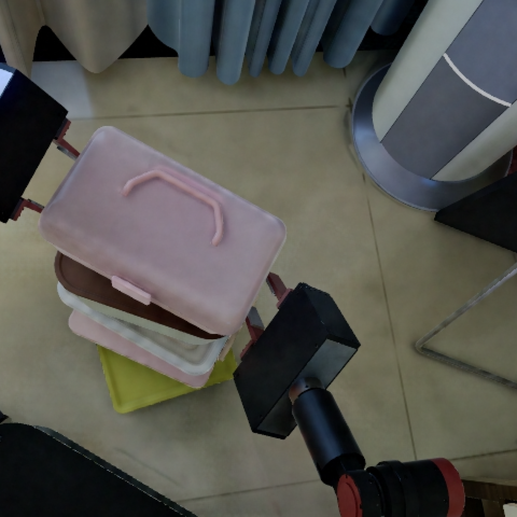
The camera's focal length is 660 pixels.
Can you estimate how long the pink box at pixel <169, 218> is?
24.5cm
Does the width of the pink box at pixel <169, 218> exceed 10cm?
yes
